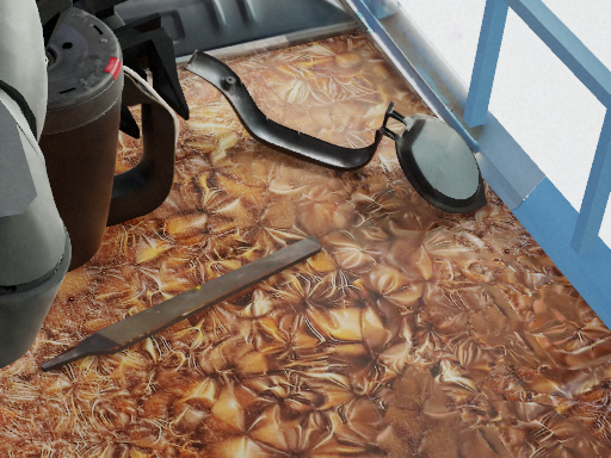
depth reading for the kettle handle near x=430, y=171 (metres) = 1.58
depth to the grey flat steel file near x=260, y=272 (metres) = 1.52
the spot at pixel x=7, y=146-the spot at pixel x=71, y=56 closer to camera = spot at pixel x=7, y=146
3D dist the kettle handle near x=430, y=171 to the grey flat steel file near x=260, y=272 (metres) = 0.20
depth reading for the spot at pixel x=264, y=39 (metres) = 1.77
